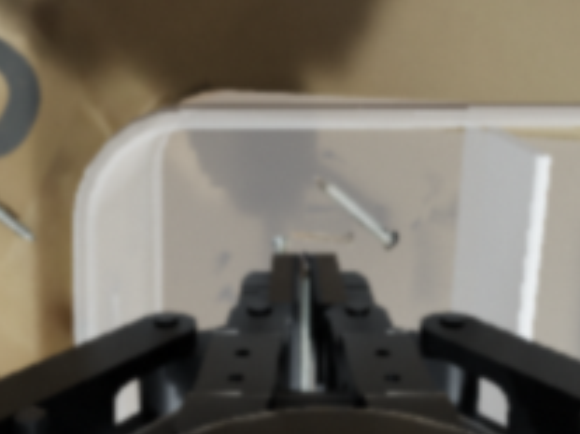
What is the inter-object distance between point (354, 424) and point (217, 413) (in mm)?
42

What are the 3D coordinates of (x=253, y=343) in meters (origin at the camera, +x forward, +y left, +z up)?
(0.147, 0.006, -0.021)

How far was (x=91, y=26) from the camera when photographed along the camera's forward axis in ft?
0.748

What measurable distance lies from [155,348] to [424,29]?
0.398ft

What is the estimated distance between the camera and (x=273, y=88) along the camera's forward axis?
0.233 meters

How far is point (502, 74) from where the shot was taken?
0.769 ft

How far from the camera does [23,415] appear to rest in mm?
133

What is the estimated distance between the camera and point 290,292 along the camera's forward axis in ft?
0.612

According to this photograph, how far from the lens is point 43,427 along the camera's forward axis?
0.133m

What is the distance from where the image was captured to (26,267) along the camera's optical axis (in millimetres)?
247

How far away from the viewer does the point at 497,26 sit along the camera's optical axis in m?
0.231

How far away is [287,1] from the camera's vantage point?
228 millimetres

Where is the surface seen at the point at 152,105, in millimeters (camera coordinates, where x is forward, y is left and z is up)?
(234, 37, 31)

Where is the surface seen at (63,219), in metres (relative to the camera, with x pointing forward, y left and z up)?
(0.242, 0.064, -0.001)
